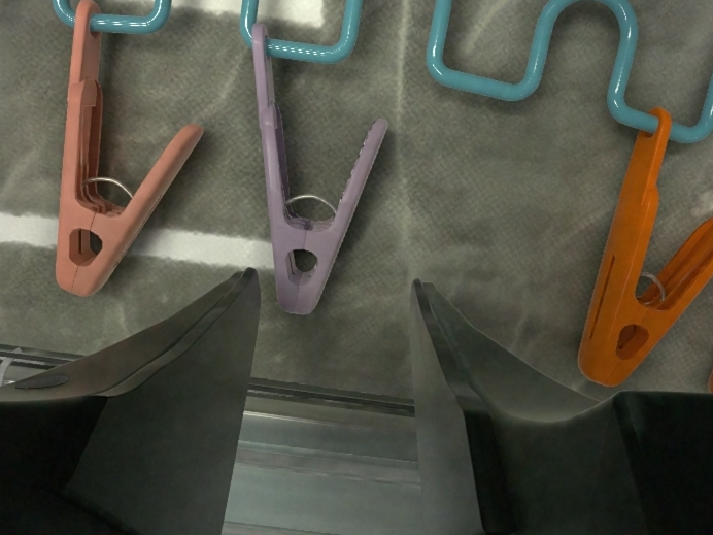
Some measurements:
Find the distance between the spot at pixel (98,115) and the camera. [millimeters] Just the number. 162
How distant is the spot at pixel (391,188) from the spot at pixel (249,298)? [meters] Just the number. 0.055
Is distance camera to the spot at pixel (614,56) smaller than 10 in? yep
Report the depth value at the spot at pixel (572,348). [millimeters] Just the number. 176
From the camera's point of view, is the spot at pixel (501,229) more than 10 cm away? yep
